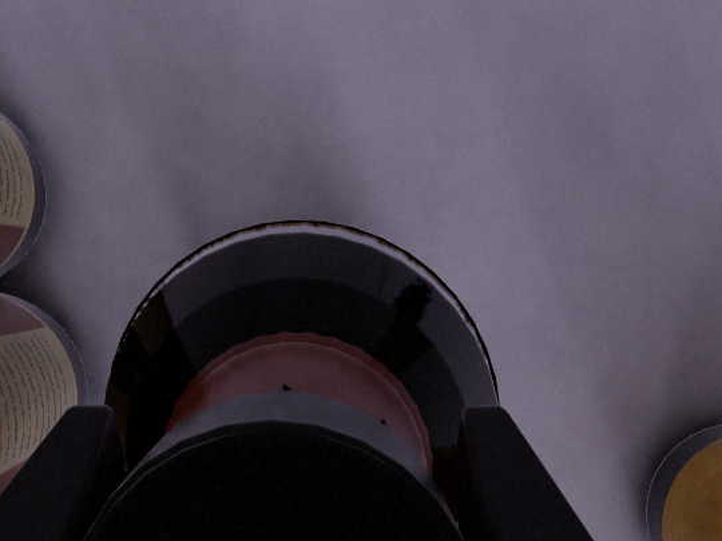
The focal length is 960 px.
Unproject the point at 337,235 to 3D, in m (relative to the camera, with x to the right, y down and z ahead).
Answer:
(-0.004, -0.006, 0.158)

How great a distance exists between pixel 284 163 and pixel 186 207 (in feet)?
0.126

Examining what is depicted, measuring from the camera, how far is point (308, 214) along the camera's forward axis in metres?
0.344

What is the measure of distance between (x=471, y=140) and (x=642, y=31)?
7.4 centimetres

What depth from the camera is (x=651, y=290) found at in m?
0.350

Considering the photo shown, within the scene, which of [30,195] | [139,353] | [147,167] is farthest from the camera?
[147,167]

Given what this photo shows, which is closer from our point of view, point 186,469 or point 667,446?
point 186,469

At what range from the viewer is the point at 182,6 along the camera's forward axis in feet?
1.118

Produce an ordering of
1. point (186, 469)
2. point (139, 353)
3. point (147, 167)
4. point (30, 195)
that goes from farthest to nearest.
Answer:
point (147, 167) > point (30, 195) > point (139, 353) > point (186, 469)

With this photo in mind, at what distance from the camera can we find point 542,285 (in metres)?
0.348

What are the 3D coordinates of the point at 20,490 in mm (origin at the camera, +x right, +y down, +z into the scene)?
(-30, 19, 84)

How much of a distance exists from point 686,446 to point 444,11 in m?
0.176

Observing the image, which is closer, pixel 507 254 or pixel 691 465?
pixel 691 465

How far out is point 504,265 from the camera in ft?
1.140

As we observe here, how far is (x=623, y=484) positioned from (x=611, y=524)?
0.049 feet

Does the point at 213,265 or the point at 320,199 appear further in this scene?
the point at 320,199

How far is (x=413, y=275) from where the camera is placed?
15.6 centimetres

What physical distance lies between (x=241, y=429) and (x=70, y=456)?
0.069ft

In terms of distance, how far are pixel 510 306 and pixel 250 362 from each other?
0.238 m

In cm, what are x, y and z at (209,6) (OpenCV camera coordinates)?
(-5.5, -9.6, 34.1)

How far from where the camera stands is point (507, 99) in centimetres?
34.6

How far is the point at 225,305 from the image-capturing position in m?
0.140

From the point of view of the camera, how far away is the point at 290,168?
34.3 centimetres
